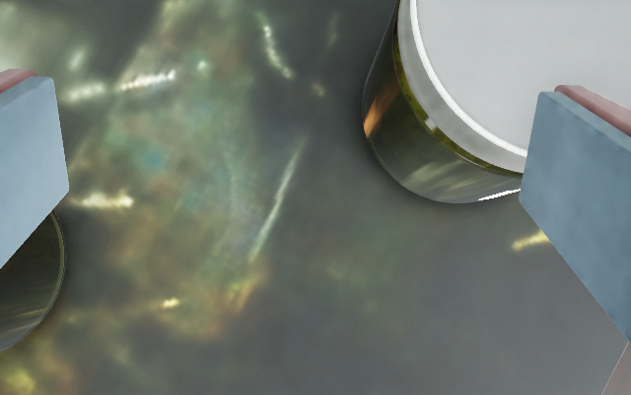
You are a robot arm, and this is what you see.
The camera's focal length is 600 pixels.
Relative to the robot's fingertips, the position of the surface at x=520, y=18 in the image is higher.
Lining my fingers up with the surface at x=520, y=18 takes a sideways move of 2 inches to the right.
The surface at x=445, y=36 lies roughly 2 inches from the fingertips.
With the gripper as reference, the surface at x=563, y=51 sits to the right.
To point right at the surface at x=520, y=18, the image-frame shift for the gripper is up.
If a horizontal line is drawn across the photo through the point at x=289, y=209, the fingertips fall above it.
